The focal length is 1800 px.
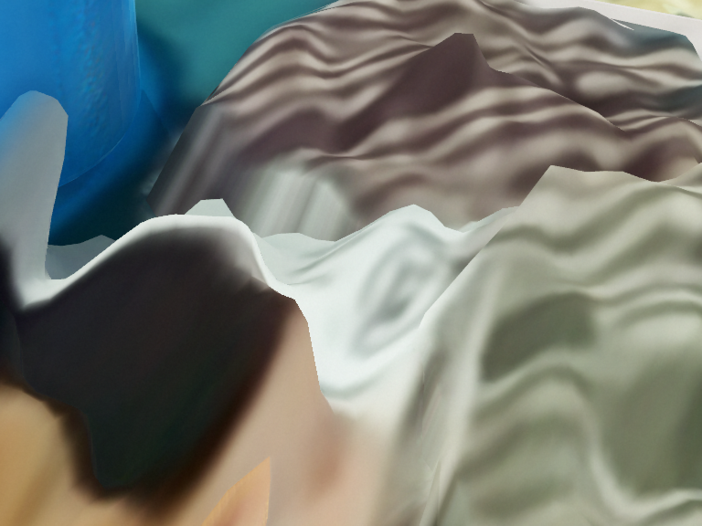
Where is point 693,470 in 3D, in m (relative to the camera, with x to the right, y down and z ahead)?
(0.077, 0.047, 0.402)

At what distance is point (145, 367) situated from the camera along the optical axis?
42.1 cm

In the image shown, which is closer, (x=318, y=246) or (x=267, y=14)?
(x=318, y=246)

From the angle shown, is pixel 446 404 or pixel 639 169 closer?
pixel 446 404

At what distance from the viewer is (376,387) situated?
41.9 cm

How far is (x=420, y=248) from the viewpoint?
1.477ft

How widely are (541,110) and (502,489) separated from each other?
5.59 inches

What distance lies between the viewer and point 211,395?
0.41 metres

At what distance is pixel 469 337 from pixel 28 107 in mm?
131

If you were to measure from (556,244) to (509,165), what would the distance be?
0.04m

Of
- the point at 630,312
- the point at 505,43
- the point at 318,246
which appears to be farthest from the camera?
the point at 505,43

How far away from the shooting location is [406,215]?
18.09 inches

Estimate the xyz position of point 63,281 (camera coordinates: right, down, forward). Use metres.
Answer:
(-0.071, 0.005, 0.443)

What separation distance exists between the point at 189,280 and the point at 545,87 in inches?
6.00

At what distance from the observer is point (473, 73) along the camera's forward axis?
0.52 metres

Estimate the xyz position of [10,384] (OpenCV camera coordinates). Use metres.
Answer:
(-0.077, 0.028, 0.407)

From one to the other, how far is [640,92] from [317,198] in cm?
11.2

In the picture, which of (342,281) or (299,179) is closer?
(342,281)

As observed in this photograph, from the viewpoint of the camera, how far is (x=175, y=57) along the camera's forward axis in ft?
1.82

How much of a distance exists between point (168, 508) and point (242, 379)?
0.03 meters

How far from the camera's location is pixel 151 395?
417mm

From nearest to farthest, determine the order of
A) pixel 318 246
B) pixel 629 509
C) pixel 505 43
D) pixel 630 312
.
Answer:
pixel 629 509, pixel 630 312, pixel 318 246, pixel 505 43

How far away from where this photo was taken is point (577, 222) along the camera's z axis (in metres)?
0.46
